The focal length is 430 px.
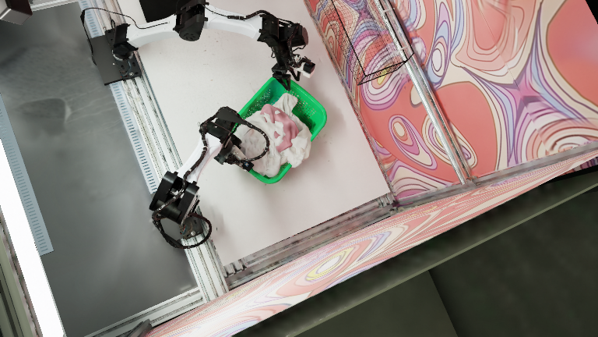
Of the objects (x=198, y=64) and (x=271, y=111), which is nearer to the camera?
(x=271, y=111)

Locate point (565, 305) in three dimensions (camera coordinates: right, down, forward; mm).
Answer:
(682, 349, 1110)

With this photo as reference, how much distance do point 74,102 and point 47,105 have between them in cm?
8.6

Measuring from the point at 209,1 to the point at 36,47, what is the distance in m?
0.645

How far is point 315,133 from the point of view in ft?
5.149

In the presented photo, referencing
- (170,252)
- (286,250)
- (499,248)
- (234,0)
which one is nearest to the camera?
(499,248)

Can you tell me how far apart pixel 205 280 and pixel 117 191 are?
0.427 meters

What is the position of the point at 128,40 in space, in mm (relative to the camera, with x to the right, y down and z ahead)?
(-562, -419, 1428)

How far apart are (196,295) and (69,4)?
1144 mm

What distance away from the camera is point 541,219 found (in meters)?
1.085

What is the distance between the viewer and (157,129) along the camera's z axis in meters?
1.554

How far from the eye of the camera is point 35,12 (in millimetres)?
1553

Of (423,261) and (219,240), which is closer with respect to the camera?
(423,261)

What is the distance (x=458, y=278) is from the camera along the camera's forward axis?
153.0 cm

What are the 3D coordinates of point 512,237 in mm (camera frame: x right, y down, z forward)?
(592, 191, 1203)

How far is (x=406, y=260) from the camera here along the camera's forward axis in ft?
2.601

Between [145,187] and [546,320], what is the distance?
129.7 cm

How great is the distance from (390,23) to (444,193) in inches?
22.23

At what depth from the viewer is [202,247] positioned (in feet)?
4.907

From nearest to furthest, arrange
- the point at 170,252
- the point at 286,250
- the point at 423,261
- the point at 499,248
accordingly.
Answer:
the point at 423,261, the point at 499,248, the point at 170,252, the point at 286,250

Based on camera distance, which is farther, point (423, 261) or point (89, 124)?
point (89, 124)

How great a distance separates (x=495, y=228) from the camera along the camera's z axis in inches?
29.44

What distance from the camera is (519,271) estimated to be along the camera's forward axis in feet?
4.019
